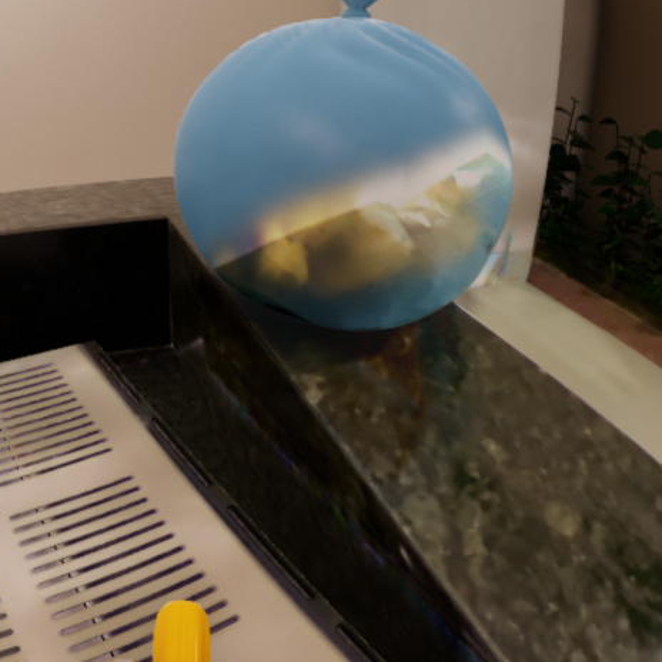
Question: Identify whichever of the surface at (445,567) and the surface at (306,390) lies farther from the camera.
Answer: the surface at (306,390)

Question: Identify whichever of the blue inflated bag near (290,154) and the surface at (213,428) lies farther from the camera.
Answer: the surface at (213,428)

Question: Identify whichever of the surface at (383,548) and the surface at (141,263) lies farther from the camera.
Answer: the surface at (141,263)

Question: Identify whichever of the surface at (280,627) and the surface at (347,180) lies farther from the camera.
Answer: the surface at (347,180)

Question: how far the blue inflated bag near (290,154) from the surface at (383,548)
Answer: 26.0 cm

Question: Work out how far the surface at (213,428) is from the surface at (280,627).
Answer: 49.9 cm

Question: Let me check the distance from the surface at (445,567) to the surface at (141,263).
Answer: 58.7 cm

